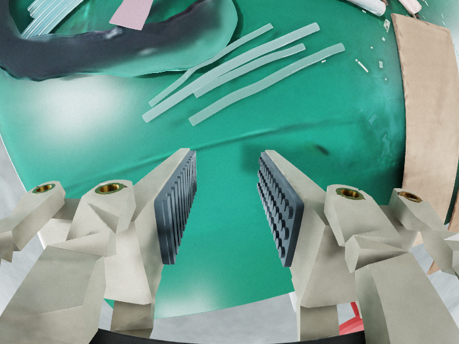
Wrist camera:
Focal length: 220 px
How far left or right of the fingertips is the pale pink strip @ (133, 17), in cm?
Left 4.6 cm
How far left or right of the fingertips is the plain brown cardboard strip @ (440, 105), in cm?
Right 18.7 cm
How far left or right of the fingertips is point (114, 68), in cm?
Left 6.3 cm
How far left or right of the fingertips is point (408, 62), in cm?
Right 13.8 cm
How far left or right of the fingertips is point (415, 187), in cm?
Right 17.3 cm
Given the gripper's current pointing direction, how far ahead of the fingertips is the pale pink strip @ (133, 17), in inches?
0.5 in
